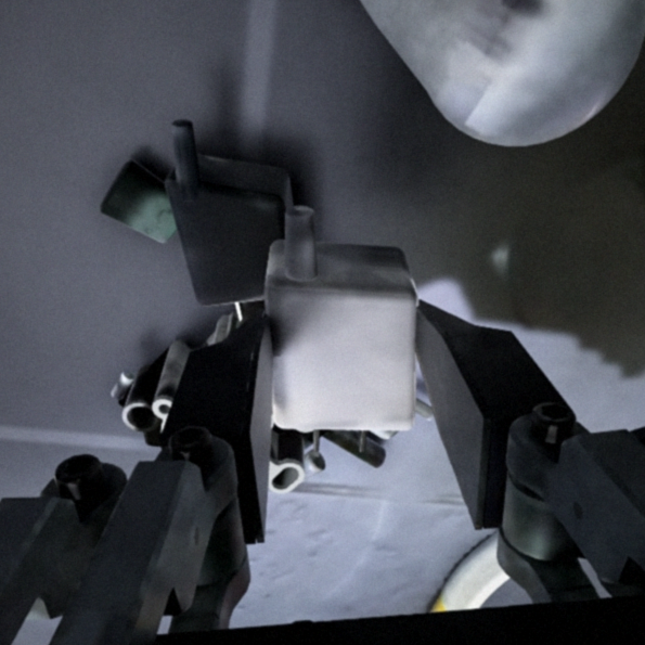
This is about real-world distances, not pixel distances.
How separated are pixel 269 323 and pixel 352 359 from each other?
0.82 inches

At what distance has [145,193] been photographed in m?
0.193

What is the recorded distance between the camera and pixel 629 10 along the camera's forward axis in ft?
0.448

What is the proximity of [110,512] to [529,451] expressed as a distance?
0.165 feet

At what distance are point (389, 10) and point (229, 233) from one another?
0.253 feet

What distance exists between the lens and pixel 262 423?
0.098m

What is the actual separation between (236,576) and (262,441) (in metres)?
0.023

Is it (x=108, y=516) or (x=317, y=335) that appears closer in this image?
(x=108, y=516)

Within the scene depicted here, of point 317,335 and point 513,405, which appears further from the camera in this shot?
point 317,335

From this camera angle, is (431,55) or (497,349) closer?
(497,349)

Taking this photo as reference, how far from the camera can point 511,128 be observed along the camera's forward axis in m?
0.153

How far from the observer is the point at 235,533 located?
0.076 m

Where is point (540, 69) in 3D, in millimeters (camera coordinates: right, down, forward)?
(51, -59, 138)

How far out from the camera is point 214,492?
0.230 ft

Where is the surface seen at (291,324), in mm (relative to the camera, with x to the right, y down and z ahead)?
(-7, 0, 127)

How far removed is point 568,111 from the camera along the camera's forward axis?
0.147 metres

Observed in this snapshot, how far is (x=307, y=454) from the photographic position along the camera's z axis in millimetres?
243
